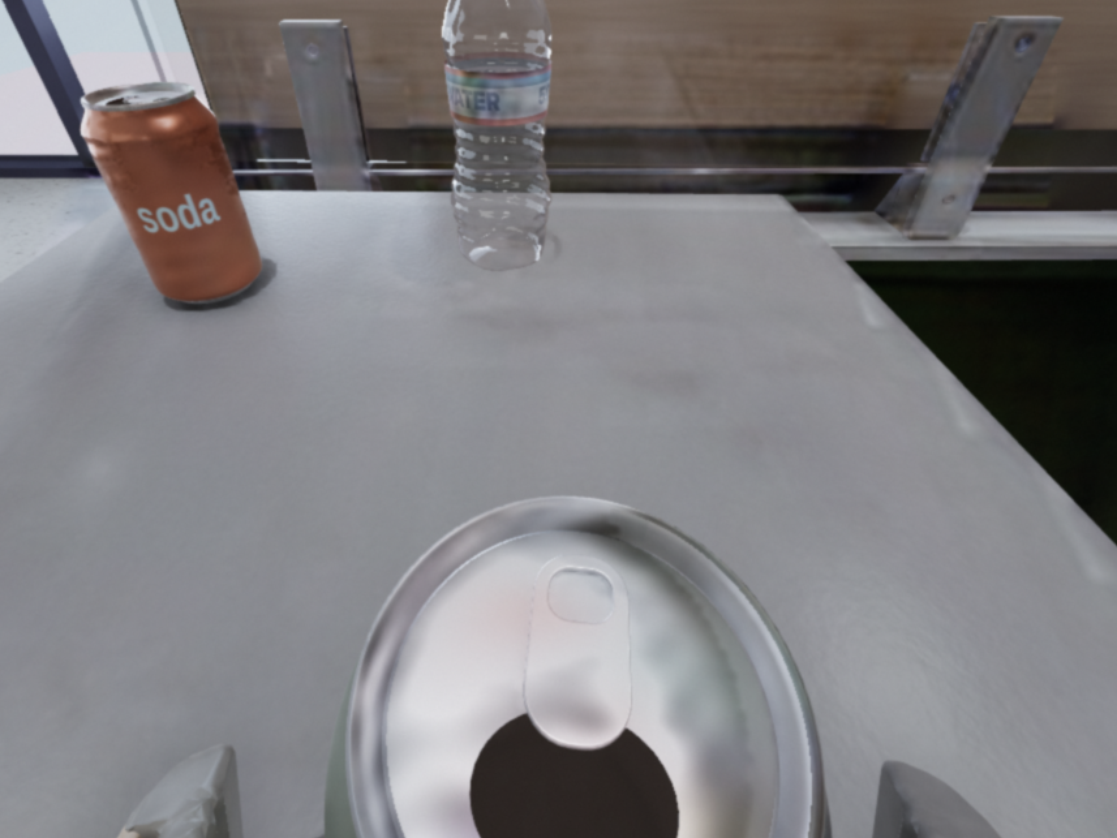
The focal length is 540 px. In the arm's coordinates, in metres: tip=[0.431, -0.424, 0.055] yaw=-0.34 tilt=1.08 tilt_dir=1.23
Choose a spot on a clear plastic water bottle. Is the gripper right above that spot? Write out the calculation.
Clear plastic water bottle: at (510, 170)
Where the gripper would land: (543, 816)
Gap right in the picture ≈ -0.011 m
Gap up in the picture ≈ 0.297 m
Picture right, in the arm's axes = (cos(yaw), sin(yaw)) = (cos(-0.34), sin(-0.34)) = (0.943, -0.333)
Picture up, in the arm's axes = (-sin(yaw), cos(yaw)) = (0.333, 0.943)
Move = gap right × picture right + gap up × picture up = -0.011 × (0.943, -0.333) + 0.297 × (0.333, 0.943) = (0.089, 0.284) m
Goal = tip + move = (0.431, -0.424) + (0.089, 0.284) = (0.520, -0.140) m
Length of the move = √(0.089² + 0.284²) = 0.298 m
Lined up (within 0.02 m)? 0.298 ≥ 0.02, so no
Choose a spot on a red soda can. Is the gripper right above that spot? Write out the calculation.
Red soda can: at (168, 192)
Where the gripper would land: (543, 816)
Gap right in the picture ≈ -0.198 m
Gap up in the picture ≈ 0.251 m
Picture right, in the arm's axes = (cos(yaw), sin(yaw)) = (cos(-0.34), sin(-0.34)) = (0.943, -0.333)
Picture up, in the arm's axes = (-sin(yaw), cos(yaw)) = (0.333, 0.943)
Move = gap right × picture right + gap up × picture up = -0.198 × (0.943, -0.333) + 0.251 × (0.333, 0.943) = (-0.103, 0.303) m
Goal = tip + move = (0.431, -0.424) + (-0.103, 0.303) = (0.328, -0.121) m
Length of the move = √((-0.103)² + 0.303²) = 0.320 m
Lined up (within 0.02 m)? 0.320 ≥ 0.02, so no
